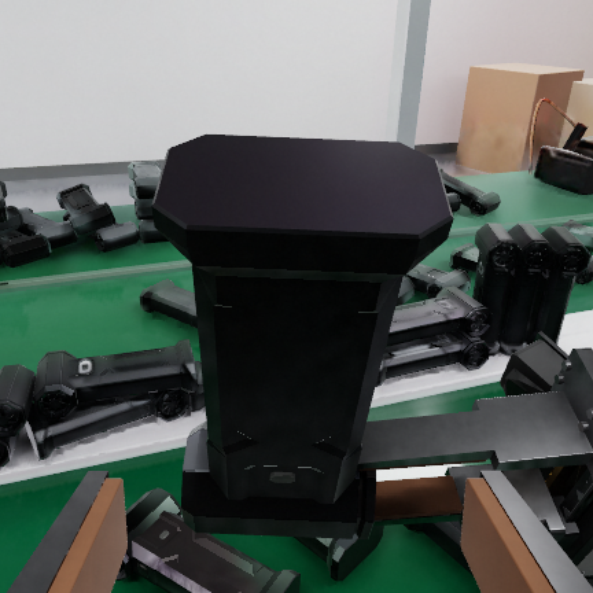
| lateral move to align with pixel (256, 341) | 0.3 in left |
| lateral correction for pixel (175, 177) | 1.0 in left |
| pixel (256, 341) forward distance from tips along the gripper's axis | 1.6 in |
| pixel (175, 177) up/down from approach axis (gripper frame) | 2.4 in up |
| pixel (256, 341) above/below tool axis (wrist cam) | 0.8 in up |
